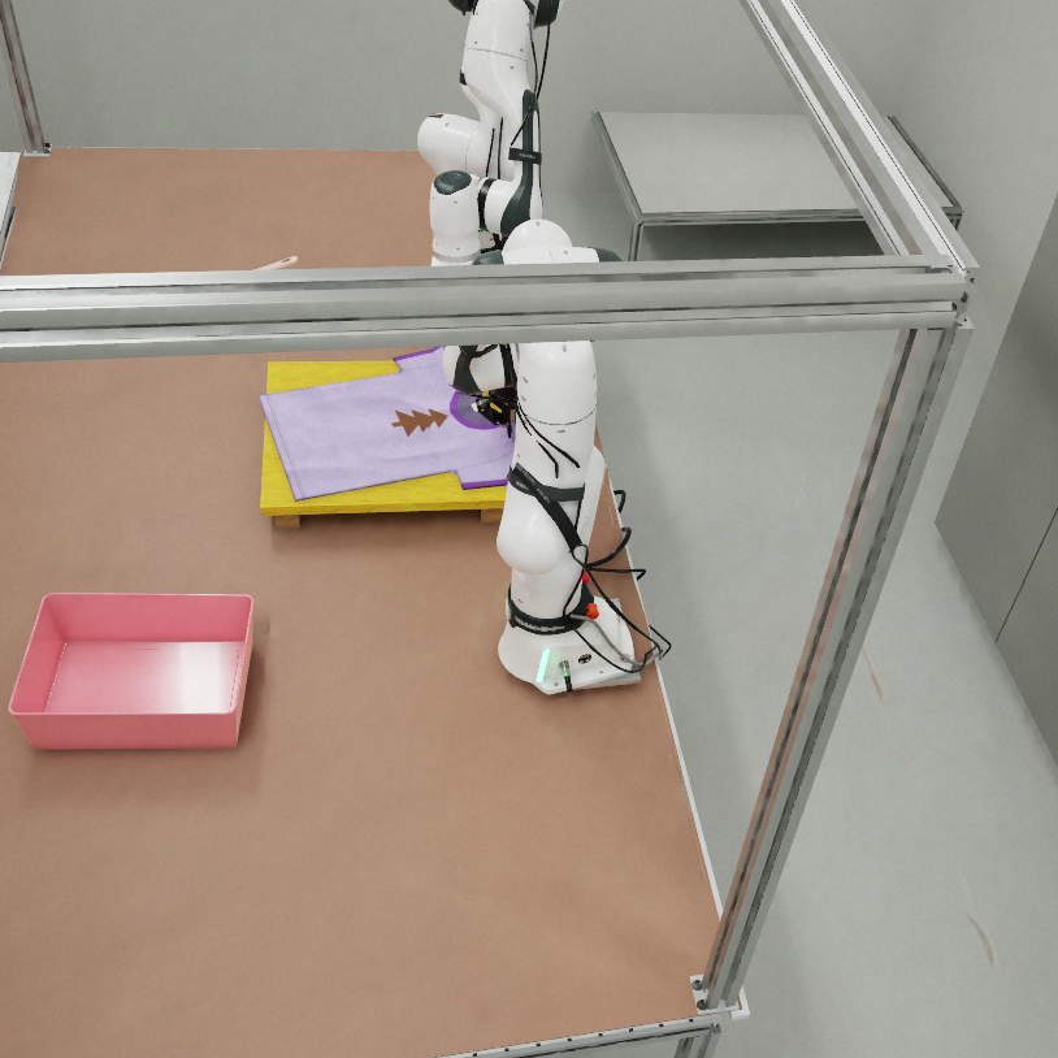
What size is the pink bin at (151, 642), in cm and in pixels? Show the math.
Physical span ~ 33.5 cm
Edges: (19, 671), (248, 671)
Span in pixels = 248 - 19 = 229 px
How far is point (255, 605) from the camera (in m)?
2.170
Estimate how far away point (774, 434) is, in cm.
382.3
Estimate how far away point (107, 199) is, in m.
2.989
